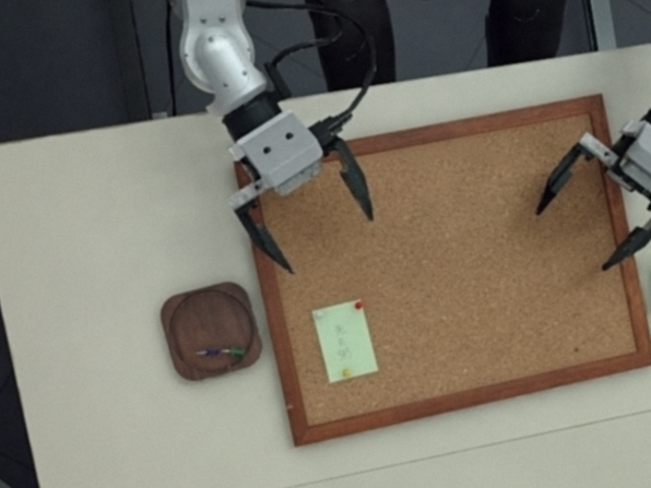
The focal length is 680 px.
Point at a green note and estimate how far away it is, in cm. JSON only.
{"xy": [339, 322], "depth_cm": 69.9}
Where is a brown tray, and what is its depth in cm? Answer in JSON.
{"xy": [210, 326], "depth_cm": 69.0}
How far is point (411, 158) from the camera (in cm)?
70.7
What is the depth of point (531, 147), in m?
0.721
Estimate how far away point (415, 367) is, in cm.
70.9
